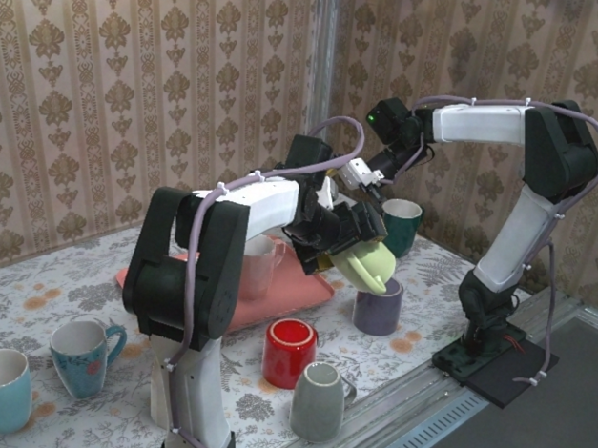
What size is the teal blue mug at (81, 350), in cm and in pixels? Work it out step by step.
True size ≈ 10.4 cm
Edge pixels: (63, 384), (97, 323)
Size in the image = √((97 − 63)² + (384 − 323)²) = 70 px
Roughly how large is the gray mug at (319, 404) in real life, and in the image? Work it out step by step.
True size ≈ 12.0 cm
Edge pixels: (303, 440), (336, 368)
Size in the image = √((336 − 303)² + (440 − 368)²) = 79 px
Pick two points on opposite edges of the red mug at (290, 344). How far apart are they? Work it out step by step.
True size ≈ 11.7 cm
Edge pixels: (284, 389), (294, 318)
Size in the image = √((294 − 284)² + (389 − 318)²) = 72 px
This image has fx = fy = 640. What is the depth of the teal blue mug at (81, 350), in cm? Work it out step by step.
Distance from the camera = focal length × true size ÷ size in the image = 640 × 10.4 ÷ 70 = 95.1 cm
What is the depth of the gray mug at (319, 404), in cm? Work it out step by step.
Distance from the camera = focal length × true size ÷ size in the image = 640 × 12.0 ÷ 79 = 97.2 cm
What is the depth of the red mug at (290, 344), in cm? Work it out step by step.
Distance from the camera = focal length × true size ÷ size in the image = 640 × 11.7 ÷ 72 = 104.0 cm
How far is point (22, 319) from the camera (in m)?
1.158
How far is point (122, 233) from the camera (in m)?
1.439
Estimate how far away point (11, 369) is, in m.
0.951
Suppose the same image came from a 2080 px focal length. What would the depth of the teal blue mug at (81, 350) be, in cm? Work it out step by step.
Distance from the camera = focal length × true size ÷ size in the image = 2080 × 10.4 ÷ 70 = 309.0 cm
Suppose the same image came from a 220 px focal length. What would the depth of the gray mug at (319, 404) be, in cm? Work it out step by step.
Distance from the camera = focal length × true size ÷ size in the image = 220 × 12.0 ÷ 79 = 33.4 cm
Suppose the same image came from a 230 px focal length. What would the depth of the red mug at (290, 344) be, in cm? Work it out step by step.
Distance from the camera = focal length × true size ÷ size in the image = 230 × 11.7 ÷ 72 = 37.4 cm
